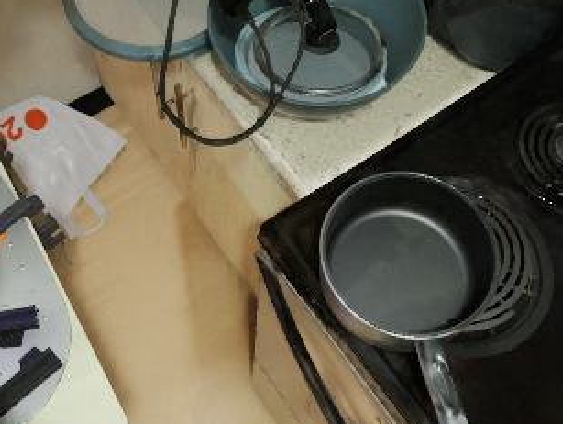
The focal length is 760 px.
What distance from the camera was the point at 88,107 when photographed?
2.046 metres

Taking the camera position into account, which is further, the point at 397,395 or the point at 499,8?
the point at 499,8

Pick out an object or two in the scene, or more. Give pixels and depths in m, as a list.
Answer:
- black pot (406,228): 0.953 m
- blue bowl (386,0): 1.105 m

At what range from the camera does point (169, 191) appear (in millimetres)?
1994

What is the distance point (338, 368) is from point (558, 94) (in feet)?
1.577

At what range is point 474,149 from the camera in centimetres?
102.9

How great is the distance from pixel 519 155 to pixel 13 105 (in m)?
1.212

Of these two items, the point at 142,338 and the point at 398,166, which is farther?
the point at 142,338

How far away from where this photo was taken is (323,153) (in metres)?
1.074

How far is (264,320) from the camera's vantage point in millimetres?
1254

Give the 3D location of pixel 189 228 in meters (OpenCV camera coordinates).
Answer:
(-0.236, 0.042, 1.952)

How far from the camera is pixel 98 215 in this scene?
1.866 meters

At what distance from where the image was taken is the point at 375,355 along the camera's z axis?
89.2cm

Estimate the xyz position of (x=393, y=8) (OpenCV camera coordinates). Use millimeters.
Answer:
(162, -295, 1098)

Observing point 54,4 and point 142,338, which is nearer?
point 54,4

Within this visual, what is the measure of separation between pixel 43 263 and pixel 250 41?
43.2 cm

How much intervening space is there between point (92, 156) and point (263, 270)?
93.9cm

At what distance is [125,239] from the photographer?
192.8cm
